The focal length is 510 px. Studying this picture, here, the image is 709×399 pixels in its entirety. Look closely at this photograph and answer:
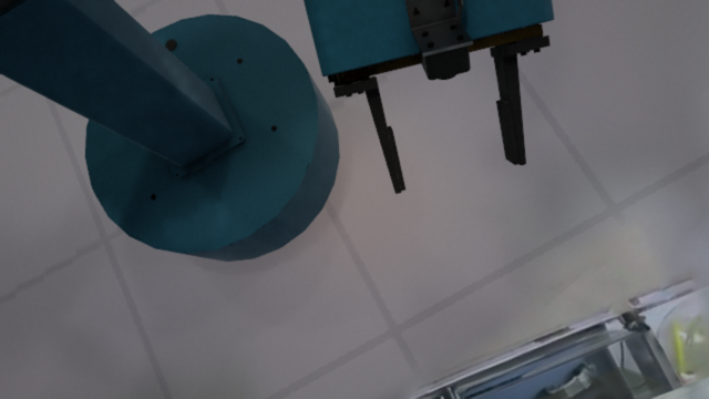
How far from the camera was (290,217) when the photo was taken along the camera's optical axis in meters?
1.15

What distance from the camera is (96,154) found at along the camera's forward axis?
118.2 cm

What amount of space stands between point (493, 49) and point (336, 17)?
106 mm

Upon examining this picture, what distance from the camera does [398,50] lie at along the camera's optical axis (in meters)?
0.30

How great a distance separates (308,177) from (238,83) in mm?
270

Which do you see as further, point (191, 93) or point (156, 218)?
point (156, 218)

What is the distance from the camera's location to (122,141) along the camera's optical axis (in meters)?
1.18

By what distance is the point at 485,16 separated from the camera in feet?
0.98

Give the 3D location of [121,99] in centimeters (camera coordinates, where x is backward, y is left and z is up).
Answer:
(-82.4, 37.4, 16.1)

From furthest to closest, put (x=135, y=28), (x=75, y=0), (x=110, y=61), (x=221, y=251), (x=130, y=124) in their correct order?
(x=221, y=251)
(x=130, y=124)
(x=135, y=28)
(x=110, y=61)
(x=75, y=0)

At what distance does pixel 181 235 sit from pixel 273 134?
0.29 metres

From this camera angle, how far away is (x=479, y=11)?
0.977ft

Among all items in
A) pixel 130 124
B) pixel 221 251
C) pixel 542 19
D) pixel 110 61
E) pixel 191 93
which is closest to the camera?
pixel 542 19

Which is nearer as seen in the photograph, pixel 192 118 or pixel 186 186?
pixel 192 118

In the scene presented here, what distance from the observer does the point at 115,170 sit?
116.6 cm

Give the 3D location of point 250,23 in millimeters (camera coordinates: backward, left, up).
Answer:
(-1179, 237, 403)

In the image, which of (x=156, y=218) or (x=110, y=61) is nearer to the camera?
(x=110, y=61)

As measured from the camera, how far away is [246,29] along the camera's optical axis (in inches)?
46.39

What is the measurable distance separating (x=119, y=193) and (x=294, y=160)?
409 mm

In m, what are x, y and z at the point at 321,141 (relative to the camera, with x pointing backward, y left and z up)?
(-1.137, 0.072, 0.129)

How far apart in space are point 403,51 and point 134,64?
1.970 feet

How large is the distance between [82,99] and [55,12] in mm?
181

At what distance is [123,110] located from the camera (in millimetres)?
852
